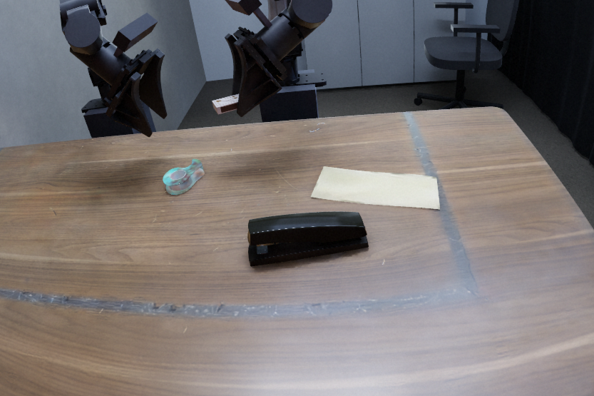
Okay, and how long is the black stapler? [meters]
0.145 metres
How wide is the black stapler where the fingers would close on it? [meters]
0.059 metres
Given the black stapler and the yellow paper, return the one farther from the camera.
the yellow paper
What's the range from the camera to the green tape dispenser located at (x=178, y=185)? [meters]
0.645 metres
